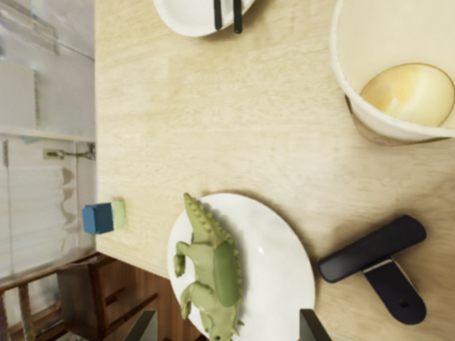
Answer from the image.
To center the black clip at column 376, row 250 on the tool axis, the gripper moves 118 millimetres right and 26 millimetres up.
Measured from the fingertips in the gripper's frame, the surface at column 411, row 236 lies 137 millimetres right, 41 millimetres up and 26 millimetres forward.
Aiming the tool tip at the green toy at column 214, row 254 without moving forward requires 14 millimetres left and 13 millimetres up.
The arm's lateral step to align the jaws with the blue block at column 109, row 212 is 174 millimetres left.
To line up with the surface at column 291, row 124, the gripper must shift right.
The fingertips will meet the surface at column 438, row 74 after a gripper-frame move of 148 millimetres right, 158 millimetres up and 18 millimetres forward.
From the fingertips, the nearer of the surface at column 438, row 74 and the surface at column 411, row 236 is the surface at column 411, row 236.
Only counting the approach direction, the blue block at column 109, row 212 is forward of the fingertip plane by 166 millimetres.
